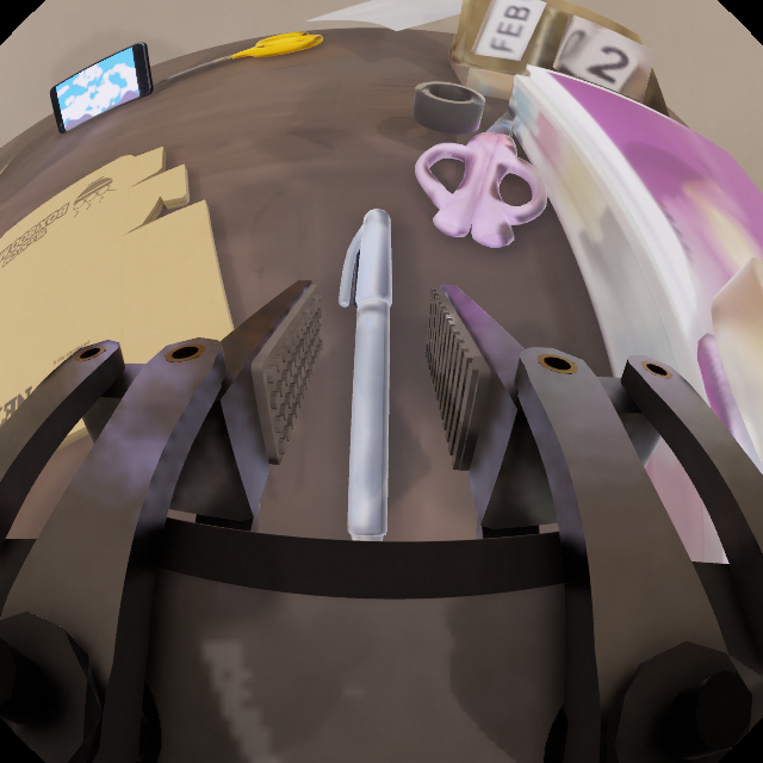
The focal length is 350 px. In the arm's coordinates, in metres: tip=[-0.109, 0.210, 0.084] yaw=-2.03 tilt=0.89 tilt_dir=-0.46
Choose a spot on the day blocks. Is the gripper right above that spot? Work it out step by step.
Day blocks: pixel (584, 43)
Where the gripper would land: (374, 343)
Gap right in the image ≈ 0.174 m
Gap up in the image ≈ 0.293 m
Image right, in the arm's axes = (cos(yaw), sin(yaw)) = (cos(-2.03), sin(-2.03)) = (-0.443, -0.896)
Image up, in the arm's axes = (-sin(yaw), cos(yaw)) = (0.896, -0.443)
Move = gap right × image right + gap up × image up = 0.174 × (-0.443, -0.896) + 0.293 × (0.896, -0.443) = (0.185, -0.286) m
Goal = tip + move = (-0.109, 0.210) + (0.185, -0.286) = (0.076, -0.076) m
Distance to move = √(0.185² + (-0.286)²) = 0.341 m
Lined up (within 0.02 m)? 0.341 ≥ 0.02, so no
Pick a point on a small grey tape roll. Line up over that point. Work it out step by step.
Small grey tape roll: pixel (439, 99)
Where the gripper would land: (374, 343)
Gap right in the image ≈ 0.029 m
Gap up in the image ≈ 0.146 m
Image right, in the arm's axes = (cos(yaw), sin(yaw)) = (cos(-2.03), sin(-2.03)) = (-0.443, -0.896)
Image up, in the arm's axes = (-sin(yaw), cos(yaw)) = (0.896, -0.443)
Move = gap right × image right + gap up × image up = 0.029 × (-0.443, -0.896) + 0.146 × (0.896, -0.443) = (0.118, -0.091) m
Goal = tip + move = (-0.109, 0.210) + (0.118, -0.091) = (0.009, 0.119) m
Distance to move = √(0.118² + (-0.091)²) = 0.149 m
Already lined up (within 0.02 m)? 0.149 ≥ 0.02, so no
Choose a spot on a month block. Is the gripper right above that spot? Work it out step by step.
Month block: pixel (496, 30)
Where the gripper would land: (374, 343)
Gap right in the image ≈ 0.089 m
Gap up in the image ≈ 0.283 m
Image right, in the arm's axes = (cos(yaw), sin(yaw)) = (cos(-2.03), sin(-2.03)) = (-0.443, -0.896)
Image up, in the arm's axes = (-sin(yaw), cos(yaw)) = (0.896, -0.443)
Move = gap right × image right + gap up × image up = 0.089 × (-0.443, -0.896) + 0.283 × (0.896, -0.443) = (0.214, -0.205) m
Goal = tip + move = (-0.109, 0.210) + (0.214, -0.205) = (0.105, 0.005) m
Distance to move = √(0.214² + (-0.205)²) = 0.296 m
Lined up (within 0.02 m)? 0.296 ≥ 0.02, so no
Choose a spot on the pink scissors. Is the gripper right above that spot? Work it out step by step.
Pink scissors: pixel (482, 154)
Where the gripper would land: (374, 343)
Gap right in the image ≈ 0.056 m
Gap up in the image ≈ 0.128 m
Image right, in the arm's axes = (cos(yaw), sin(yaw)) = (cos(-2.03), sin(-2.03)) = (-0.443, -0.896)
Image up, in the arm's axes = (-sin(yaw), cos(yaw)) = (0.896, -0.443)
Move = gap right × image right + gap up × image up = 0.056 × (-0.443, -0.896) + 0.128 × (0.896, -0.443) = (0.090, -0.107) m
Goal = tip + move = (-0.109, 0.210) + (0.090, -0.107) = (-0.019, 0.103) m
Distance to move = √(0.090² + (-0.107)²) = 0.140 m
Lined up (within 0.02 m)? 0.140 ≥ 0.02, so no
